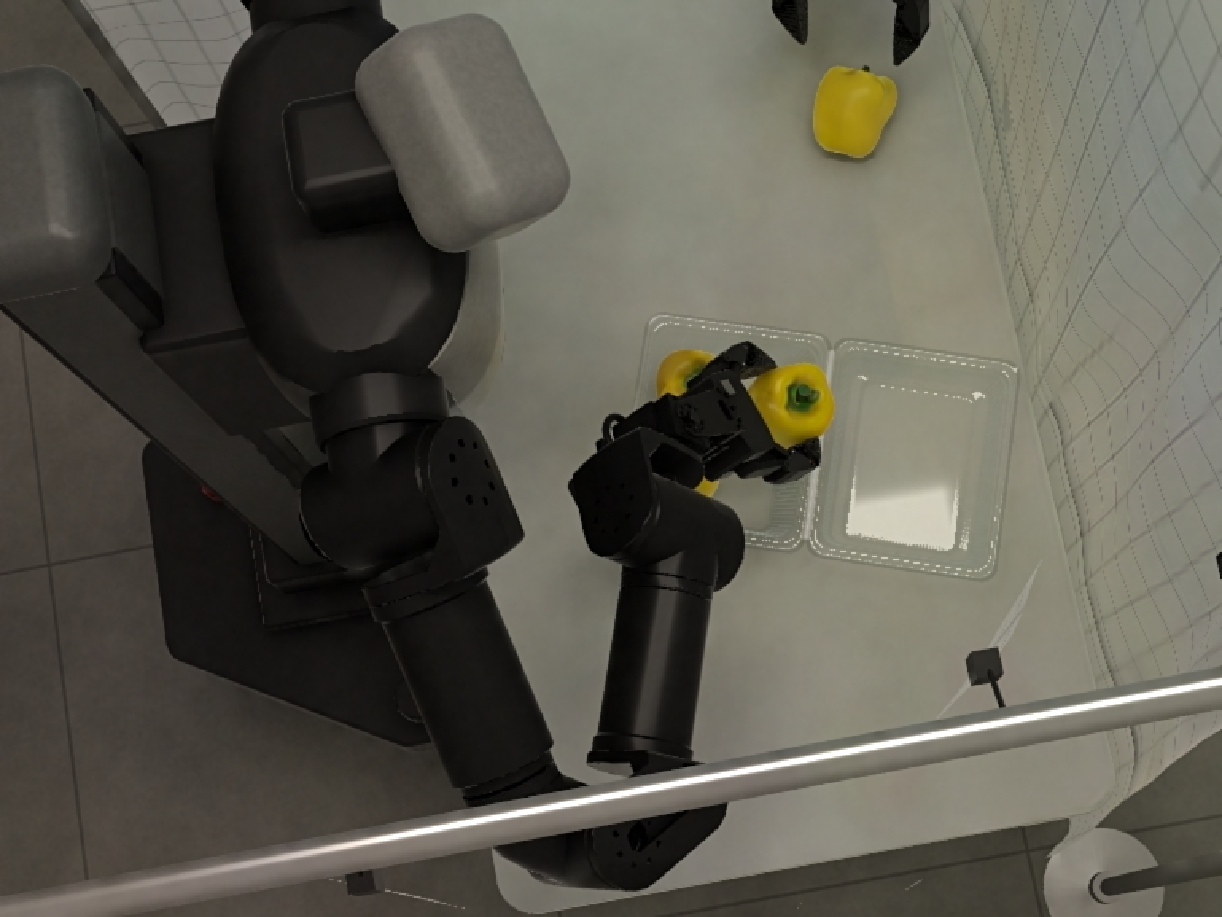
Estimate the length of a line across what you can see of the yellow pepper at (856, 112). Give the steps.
Physical size ≈ 7.4 cm
Edge pixels: (816, 92), (883, 126)
Apparent size = √((883 − 816)² + (126 − 92)²) = 75 px
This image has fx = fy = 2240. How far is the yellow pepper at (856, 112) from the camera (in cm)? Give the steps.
Distance from the camera = focal length × physical size / apparent size = 2240 × 7.4 / 75 = 221.0 cm
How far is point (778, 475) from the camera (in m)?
1.989
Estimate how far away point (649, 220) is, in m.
2.281
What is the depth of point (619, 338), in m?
2.256
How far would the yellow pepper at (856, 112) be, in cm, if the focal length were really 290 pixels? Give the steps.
Distance from the camera = focal length × physical size / apparent size = 290 × 7.4 / 75 = 28.6 cm
